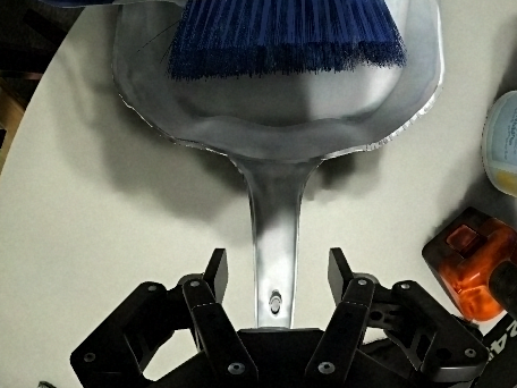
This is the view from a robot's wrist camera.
> In which direction and by how much should the end effector translate sideways to align with the orange cordless drill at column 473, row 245?
0.17 meters right.
> Need the vertical delta between the gripper's pointing axis and the point at column 14, row 296 in tool coordinates.
0.15 meters down.
> Please report the left/right offset of the point at column 14, row 296 from the gripper.
0.38 meters left.
> How far are the tips of the gripper jaws from the point at column 265, row 229?
0.03 meters.
